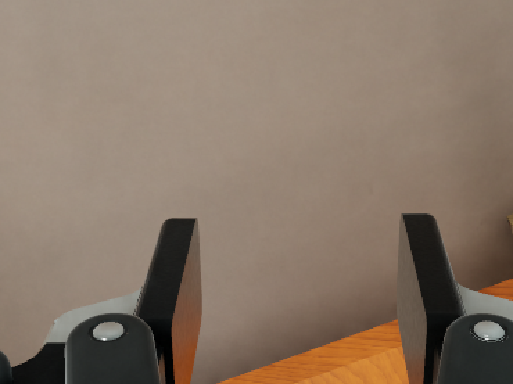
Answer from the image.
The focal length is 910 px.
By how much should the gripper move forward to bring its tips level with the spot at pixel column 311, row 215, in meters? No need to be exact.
0.27 m
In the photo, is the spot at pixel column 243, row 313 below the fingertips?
yes
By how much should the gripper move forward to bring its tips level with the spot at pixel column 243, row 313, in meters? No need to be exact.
0.27 m
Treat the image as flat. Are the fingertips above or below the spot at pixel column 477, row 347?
above
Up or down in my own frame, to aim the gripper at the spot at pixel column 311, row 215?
down
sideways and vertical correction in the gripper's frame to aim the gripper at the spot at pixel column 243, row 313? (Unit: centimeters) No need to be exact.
3 cm to the left, 18 cm down
